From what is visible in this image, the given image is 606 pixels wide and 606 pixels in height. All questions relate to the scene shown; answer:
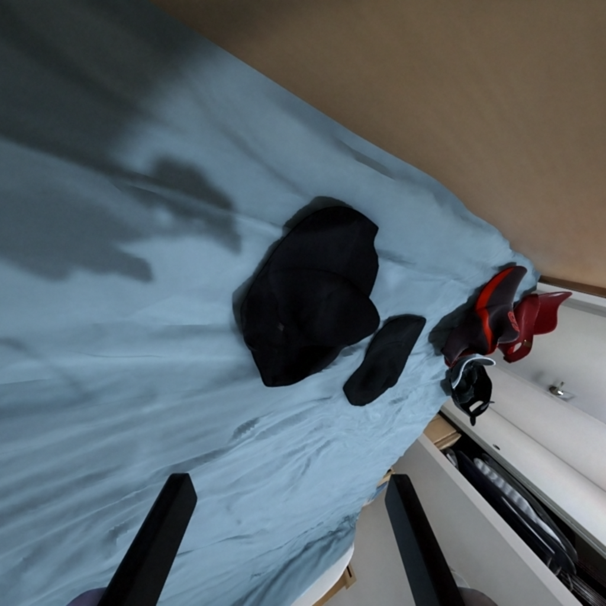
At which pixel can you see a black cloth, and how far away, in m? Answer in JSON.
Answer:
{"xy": [367, 379], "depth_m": 0.409}

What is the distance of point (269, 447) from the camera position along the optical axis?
0.42 m

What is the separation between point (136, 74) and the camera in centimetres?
11.2

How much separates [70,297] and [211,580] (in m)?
1.10

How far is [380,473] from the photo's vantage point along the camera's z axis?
89.6 cm

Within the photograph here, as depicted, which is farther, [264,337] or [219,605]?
[219,605]

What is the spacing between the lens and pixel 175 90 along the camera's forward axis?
0.397ft

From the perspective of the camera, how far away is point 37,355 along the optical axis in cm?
14.9

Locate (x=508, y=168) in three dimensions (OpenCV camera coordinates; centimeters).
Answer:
(17.0, -11.2, 14.7)

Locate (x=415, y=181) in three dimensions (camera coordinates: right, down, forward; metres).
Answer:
(0.124, -0.133, 0.196)

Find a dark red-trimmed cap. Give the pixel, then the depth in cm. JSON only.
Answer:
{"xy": [495, 323], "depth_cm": 41.3}

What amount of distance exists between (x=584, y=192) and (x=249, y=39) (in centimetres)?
27.9

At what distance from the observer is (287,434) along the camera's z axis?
1.371 feet

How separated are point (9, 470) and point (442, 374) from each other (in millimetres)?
877

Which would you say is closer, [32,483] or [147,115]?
[147,115]

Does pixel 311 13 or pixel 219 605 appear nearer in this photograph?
pixel 311 13

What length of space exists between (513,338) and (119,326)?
684 mm

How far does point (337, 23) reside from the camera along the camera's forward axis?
0.284ft

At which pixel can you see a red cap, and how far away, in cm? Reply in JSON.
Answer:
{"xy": [543, 308], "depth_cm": 58.9}

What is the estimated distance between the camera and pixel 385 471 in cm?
92.8
